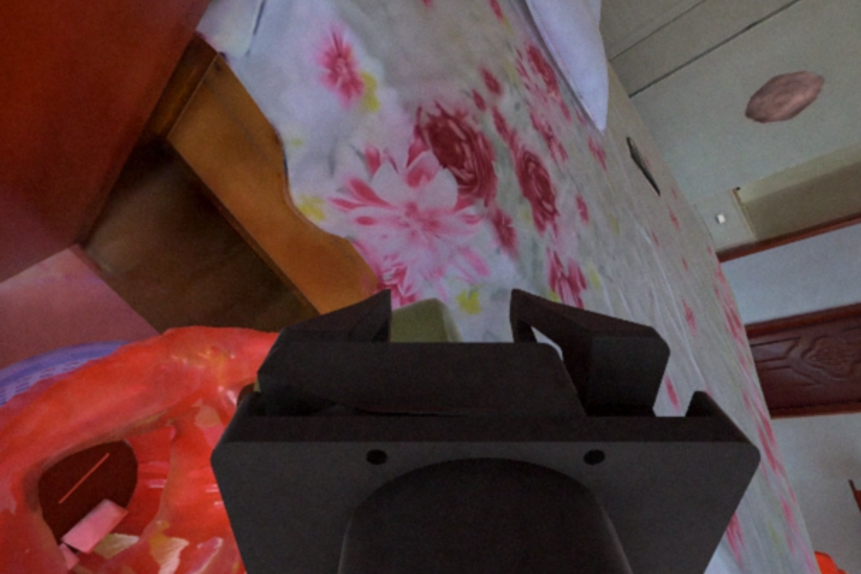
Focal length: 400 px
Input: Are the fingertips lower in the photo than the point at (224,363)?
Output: no
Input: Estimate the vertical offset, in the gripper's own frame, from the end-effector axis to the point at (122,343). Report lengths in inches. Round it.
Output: down by 6 in
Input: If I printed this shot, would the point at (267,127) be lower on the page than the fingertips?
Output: no
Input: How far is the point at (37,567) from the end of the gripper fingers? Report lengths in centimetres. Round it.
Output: about 43 cm
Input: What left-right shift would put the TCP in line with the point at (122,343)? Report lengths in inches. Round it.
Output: left by 12 in
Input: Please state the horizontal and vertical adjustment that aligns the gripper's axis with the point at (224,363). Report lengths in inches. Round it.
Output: left by 8 in and down by 6 in
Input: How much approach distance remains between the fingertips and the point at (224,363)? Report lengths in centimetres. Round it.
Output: about 15 cm
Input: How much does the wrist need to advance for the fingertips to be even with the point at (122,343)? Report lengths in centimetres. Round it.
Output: about 16 cm
